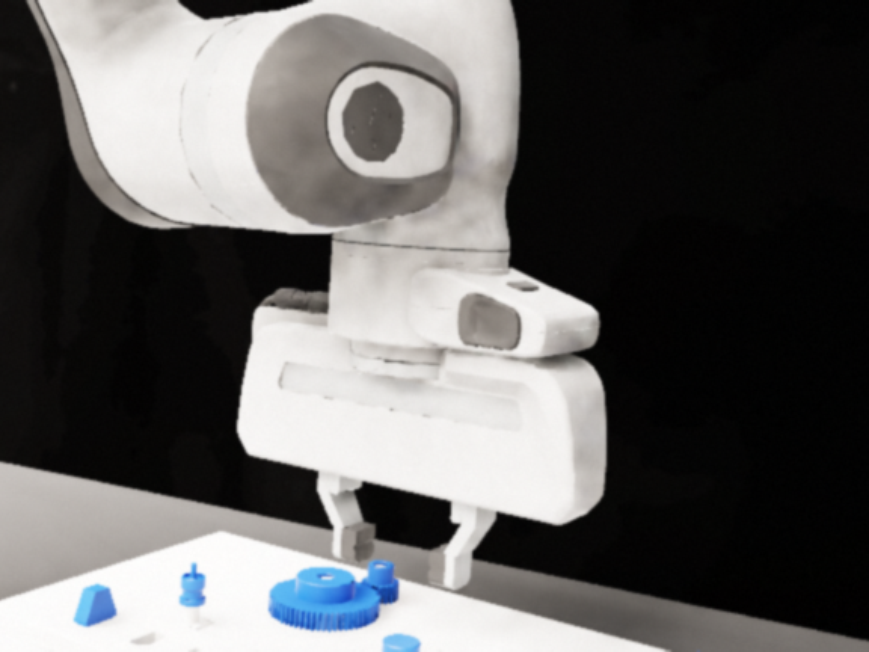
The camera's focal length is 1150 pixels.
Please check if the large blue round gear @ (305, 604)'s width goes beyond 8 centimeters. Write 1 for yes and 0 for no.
0
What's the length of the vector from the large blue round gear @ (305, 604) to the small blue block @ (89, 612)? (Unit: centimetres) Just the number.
12
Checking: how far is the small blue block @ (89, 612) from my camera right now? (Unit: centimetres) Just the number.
58
